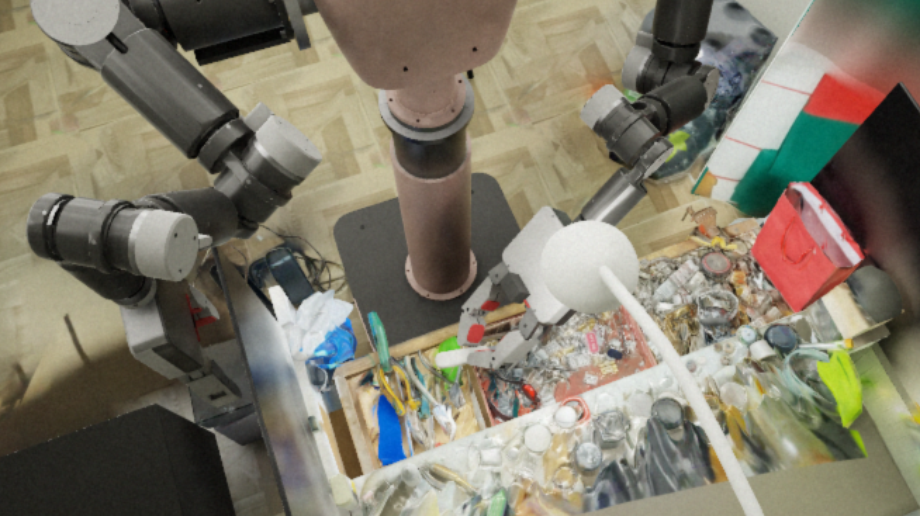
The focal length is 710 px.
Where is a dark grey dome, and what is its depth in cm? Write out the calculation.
Location: (872, 287)
Opposite edges: (859, 269), (895, 317)
Size in the image = sqrt((895 - 859)^2 + (317 - 269)^2) = 60 px
Actual size ≈ 8.6 cm
Distance from the camera = focal length * actual size / size in the image = 710 * 8.6 / 60 = 101.8 cm
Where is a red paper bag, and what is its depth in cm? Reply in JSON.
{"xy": [822, 259], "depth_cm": 112.0}
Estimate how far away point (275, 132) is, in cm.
78.8
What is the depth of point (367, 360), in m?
1.205
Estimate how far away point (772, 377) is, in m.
1.114
